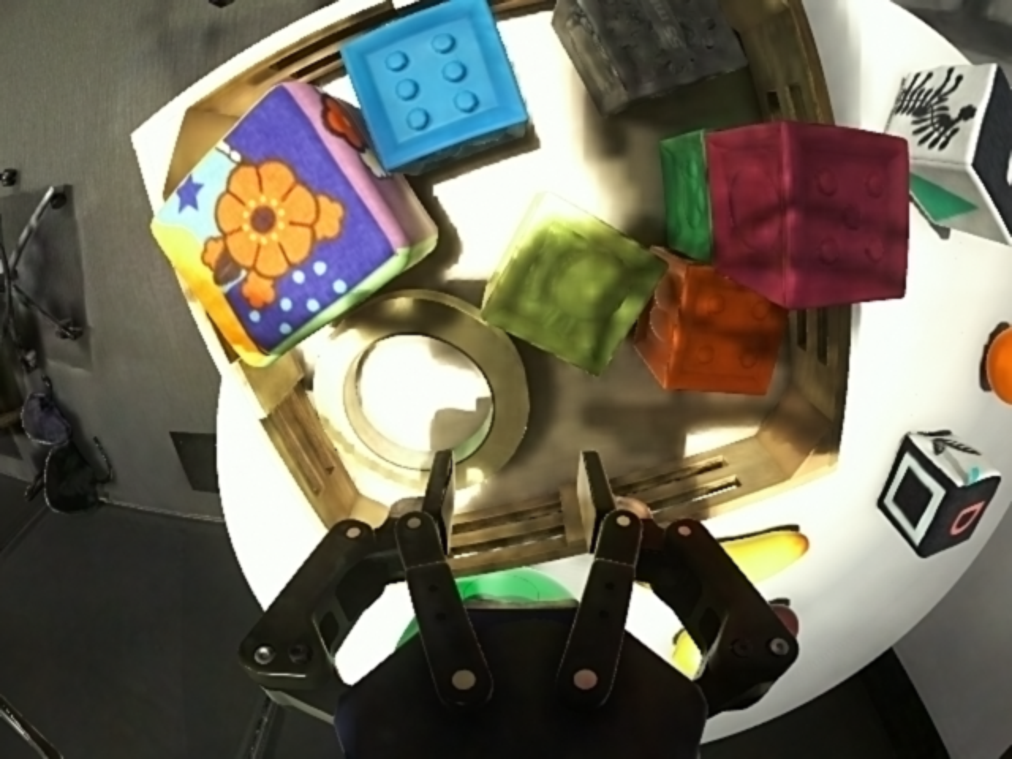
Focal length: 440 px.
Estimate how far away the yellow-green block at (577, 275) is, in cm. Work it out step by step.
Physical span ≈ 5.3 cm
Edges: (539, 347), (606, 223)
Apparent span = √((606 − 539)² + (347 − 223)²) = 141 px
Depth = focal length × physical span ÷ apparent span = 440 × 5.3 ÷ 141 = 16.5 cm
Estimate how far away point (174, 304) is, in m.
0.949
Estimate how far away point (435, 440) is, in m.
0.248
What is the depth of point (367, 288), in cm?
13.6
